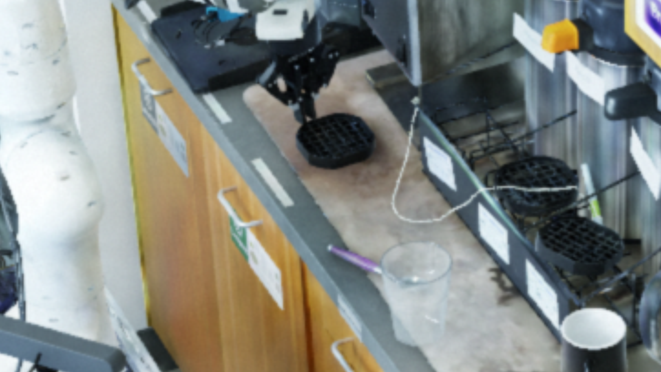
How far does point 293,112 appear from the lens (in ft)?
14.69

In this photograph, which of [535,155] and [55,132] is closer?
[55,132]

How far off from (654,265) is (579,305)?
15.9cm

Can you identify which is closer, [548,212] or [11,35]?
[11,35]

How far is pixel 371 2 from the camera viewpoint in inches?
172.90

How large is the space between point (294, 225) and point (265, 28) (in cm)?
29.3

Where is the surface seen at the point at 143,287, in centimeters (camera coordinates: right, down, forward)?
(-32.0, 17.3, 524.4)

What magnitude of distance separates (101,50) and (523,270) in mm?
1138

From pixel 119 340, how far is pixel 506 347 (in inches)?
21.16

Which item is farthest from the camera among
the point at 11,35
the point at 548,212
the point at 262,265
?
the point at 262,265

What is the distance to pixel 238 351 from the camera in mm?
4775

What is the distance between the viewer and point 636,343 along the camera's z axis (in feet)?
13.09

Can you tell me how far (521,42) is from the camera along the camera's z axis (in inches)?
166.64

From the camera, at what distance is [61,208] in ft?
12.55

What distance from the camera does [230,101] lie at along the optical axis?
451.6cm

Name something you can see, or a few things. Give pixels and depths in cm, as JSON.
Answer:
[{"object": "drip tray", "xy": [552, 254], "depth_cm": 395.9}, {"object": "mug", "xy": [598, 330], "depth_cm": 392.9}]

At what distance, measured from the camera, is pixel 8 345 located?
3279 mm

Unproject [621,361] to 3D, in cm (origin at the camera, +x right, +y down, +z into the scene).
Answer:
(36.7, 22.2, 388.2)
